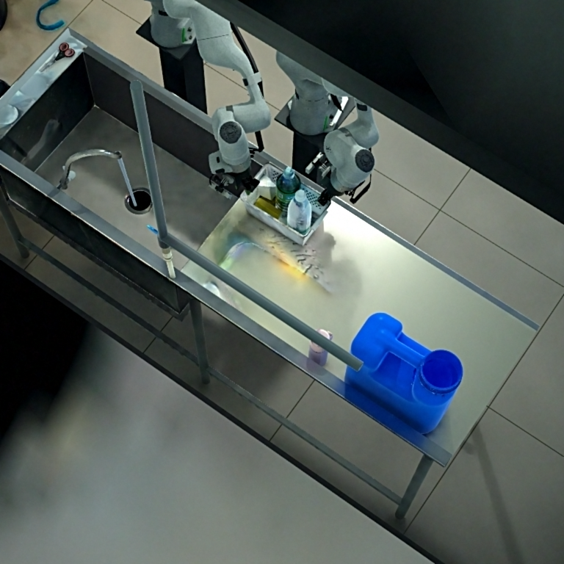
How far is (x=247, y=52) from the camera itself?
3.668 m

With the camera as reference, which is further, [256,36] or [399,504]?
[399,504]

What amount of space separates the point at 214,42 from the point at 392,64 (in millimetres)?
1616

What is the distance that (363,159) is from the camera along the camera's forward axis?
3.546m

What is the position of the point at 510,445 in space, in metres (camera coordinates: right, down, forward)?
(0.888, 0.636, 4.573)

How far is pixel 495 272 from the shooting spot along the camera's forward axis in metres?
4.863

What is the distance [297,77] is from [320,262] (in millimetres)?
608

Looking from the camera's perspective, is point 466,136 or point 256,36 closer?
point 466,136

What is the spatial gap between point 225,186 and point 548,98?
244.2 centimetres

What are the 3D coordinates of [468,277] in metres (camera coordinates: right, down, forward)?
(0.769, -0.020, 4.852)

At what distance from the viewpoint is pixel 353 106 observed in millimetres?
4099

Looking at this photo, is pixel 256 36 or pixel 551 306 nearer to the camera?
pixel 256 36

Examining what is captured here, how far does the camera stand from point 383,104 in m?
2.050

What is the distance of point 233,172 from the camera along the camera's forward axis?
369.2cm

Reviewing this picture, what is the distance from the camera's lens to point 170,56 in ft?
14.235

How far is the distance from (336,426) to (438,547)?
23.59 inches

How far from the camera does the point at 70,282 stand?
4818 millimetres
